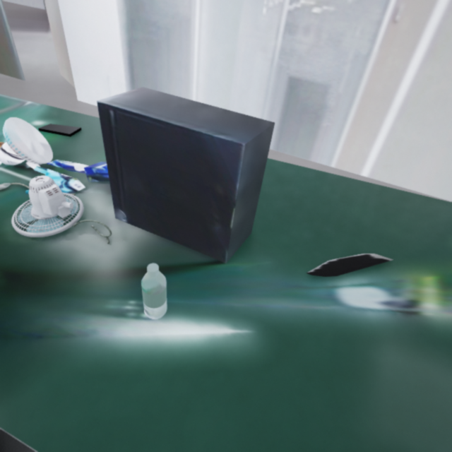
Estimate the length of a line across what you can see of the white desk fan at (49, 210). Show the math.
Actual size ≈ 17.0 cm
Edge pixels: (36, 237), (60, 189)
Size in the image = sqrt((60 - 36)^2 + (237 - 189)^2) = 54 px
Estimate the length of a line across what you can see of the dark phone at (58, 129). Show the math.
Actual size ≈ 18.0 cm
Edge pixels: (40, 127), (77, 132)
Size in the image = sqrt((77 - 40)^2 + (132 - 127)^2) = 37 px
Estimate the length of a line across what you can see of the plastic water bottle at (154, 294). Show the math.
Actual size ≈ 5.9 cm
Edge pixels: (142, 295), (166, 294)
Size in the image = sqrt((166 - 142)^2 + (295 - 294)^2) = 24 px
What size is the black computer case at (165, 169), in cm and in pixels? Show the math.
Actual size ≈ 49.3 cm
Edge pixels: (105, 153), (259, 195)
Size in the image = sqrt((259 - 105)^2 + (195 - 153)^2) = 160 px
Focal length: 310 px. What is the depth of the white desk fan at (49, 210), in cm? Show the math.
Distance from the camera = focal length * actual size / size in the image = 310 * 17.0 / 54 = 97.6 cm
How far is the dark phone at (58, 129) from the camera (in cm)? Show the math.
Distance from the camera = focal length * actual size / size in the image = 310 * 18.0 / 37 = 150.8 cm
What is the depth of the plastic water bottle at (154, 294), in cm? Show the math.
Distance from the camera = focal length * actual size / size in the image = 310 * 5.9 / 24 = 76.2 cm
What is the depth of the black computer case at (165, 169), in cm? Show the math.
Distance from the camera = focal length * actual size / size in the image = 310 * 49.3 / 160 = 95.5 cm
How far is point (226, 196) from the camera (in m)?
0.859
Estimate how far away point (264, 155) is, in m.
0.912
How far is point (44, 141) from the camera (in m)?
1.332
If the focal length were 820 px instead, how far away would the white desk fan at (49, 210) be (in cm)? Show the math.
Distance from the camera = focal length * actual size / size in the image = 820 * 17.0 / 54 = 258.1 cm
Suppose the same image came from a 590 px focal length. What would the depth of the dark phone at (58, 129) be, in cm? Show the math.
Distance from the camera = focal length * actual size / size in the image = 590 * 18.0 / 37 = 287.0 cm
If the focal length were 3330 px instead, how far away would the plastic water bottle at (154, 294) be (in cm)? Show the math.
Distance from the camera = focal length * actual size / size in the image = 3330 * 5.9 / 24 = 818.6 cm
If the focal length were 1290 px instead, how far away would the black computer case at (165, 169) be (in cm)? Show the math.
Distance from the camera = focal length * actual size / size in the image = 1290 * 49.3 / 160 = 397.5 cm
